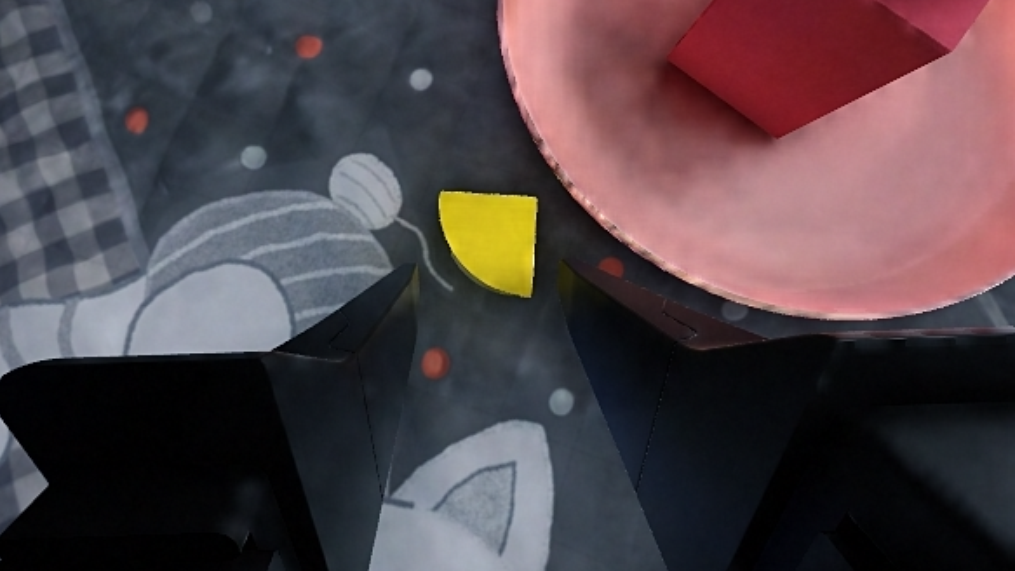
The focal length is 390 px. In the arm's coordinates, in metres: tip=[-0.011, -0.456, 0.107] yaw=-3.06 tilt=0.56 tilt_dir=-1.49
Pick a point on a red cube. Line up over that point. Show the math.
Red cube: at (817, 2)
Spot straight below the gripper: (483, 281)
Offset right in the image: about 0.087 m
Offset up in the image: about 0.068 m
Image right, in the arm's axes = (cos(yaw), sin(yaw)) = (cos(-3.06), sin(-3.06)) = (-0.997, -0.082)
Image up, in the arm's axes = (-sin(yaw), cos(yaw)) = (0.082, -0.997)
Move = offset right * image right + offset up * image up = 0.087 * (-0.997, -0.082) + 0.068 * (0.082, -0.997) = (-0.081, -0.075) m
Target = tip + move = (-0.011, -0.456) + (-0.081, -0.075) = (-0.092, -0.531) m
Distance to move = sqrt((-0.081)^2 + (-0.075)^2) = 0.110 m
Lined up before moving (within 0.02 m)? 0.110 >= 0.02, so no
